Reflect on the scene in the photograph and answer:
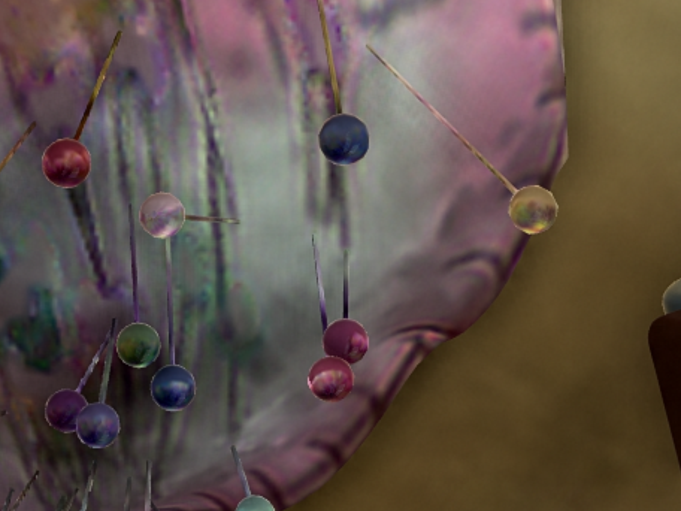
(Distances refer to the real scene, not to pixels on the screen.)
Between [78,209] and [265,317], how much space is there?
0.021 metres

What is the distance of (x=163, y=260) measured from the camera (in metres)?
0.161

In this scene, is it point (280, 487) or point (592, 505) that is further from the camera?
point (592, 505)

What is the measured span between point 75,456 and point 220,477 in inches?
0.61

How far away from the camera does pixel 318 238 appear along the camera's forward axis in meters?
0.160

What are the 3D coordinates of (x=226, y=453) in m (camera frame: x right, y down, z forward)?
(-0.012, 0.020, 0.171)

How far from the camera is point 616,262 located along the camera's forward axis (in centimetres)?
18.7

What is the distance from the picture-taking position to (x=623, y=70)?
0.177 metres

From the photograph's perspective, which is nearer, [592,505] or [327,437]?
[327,437]

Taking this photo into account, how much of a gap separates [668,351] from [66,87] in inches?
2.41

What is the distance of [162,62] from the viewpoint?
15.7 cm

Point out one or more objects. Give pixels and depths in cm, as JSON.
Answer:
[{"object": "pale pink pincushion", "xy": [169, 307], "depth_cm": 15.4}]

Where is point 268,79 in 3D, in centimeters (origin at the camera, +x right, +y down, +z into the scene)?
(-0.7, -1.6, 15.6)

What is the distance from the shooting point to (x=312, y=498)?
199 millimetres

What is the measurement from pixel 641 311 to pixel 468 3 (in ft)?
0.165

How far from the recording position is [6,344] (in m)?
0.165

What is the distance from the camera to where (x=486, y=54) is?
15.6 cm
